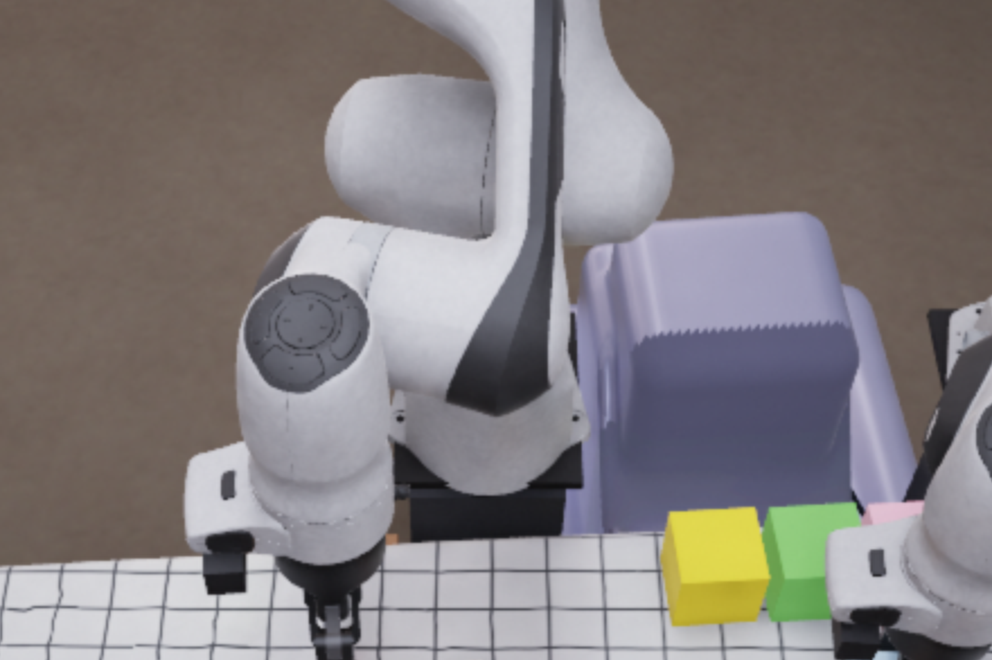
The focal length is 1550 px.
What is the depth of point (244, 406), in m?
0.863
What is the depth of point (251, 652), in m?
1.323
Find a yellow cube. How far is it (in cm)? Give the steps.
Location: (711, 541)
Endpoints: (711, 509), (719, 623)
Span in pixels = sqrt((719 - 711)^2 + (623 - 509)^2) = 114 px
Real span ≈ 9.7 cm
Depth = focal length * real span / span in pixels = 1550 * 9.7 / 114 = 131.9 cm
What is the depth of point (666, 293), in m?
1.466
